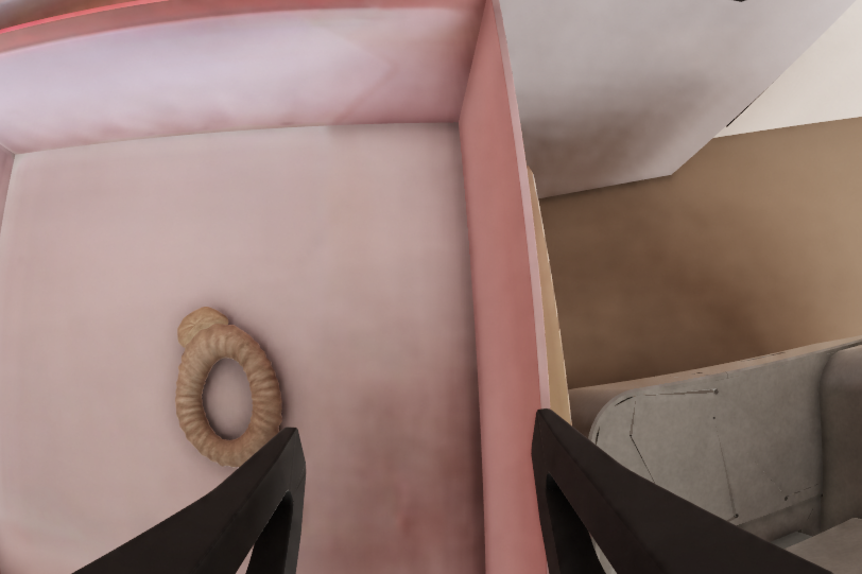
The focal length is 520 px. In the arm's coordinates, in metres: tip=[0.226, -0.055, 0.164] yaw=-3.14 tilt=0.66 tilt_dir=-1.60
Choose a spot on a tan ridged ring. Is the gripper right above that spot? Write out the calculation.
Tan ridged ring: at (216, 341)
Going straight down, the gripper lands at: (413, 408)
Offset right in the image ≈ -0.095 m
Offset up in the image ≈ 0.032 m
Image right, in the arm's axes = (cos(yaw), sin(yaw)) = (cos(-3.14), sin(-3.14)) = (-1.000, -0.002)
Image up, in the arm's axes = (-sin(yaw), cos(yaw)) = (0.002, -1.000)
Move = offset right * image right + offset up * image up = -0.095 * (-1.000, -0.002) + 0.032 * (0.002, -1.000) = (0.095, -0.032) m
Target = tip + move = (0.226, -0.055) + (0.095, -0.032) = (0.321, -0.087) m
Length of the move = sqrt(0.095^2 + (-0.032)^2) = 0.100 m
Lined up (within 0.02 m)? 0.100 >= 0.02, so no
